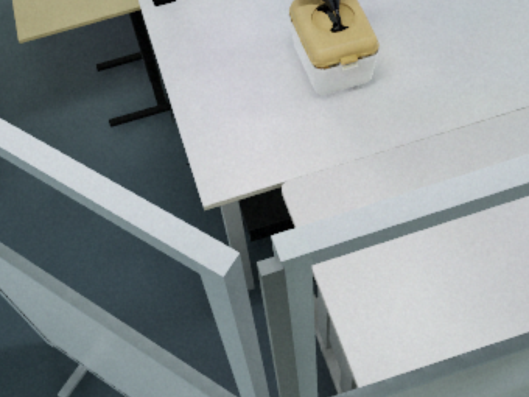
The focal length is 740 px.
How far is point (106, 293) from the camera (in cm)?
266.1
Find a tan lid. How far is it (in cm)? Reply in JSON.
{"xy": [344, 44], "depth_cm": 193.4}
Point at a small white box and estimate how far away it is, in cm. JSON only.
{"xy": [363, 72], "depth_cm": 203.1}
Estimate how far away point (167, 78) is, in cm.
218.9
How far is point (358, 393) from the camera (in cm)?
133.7
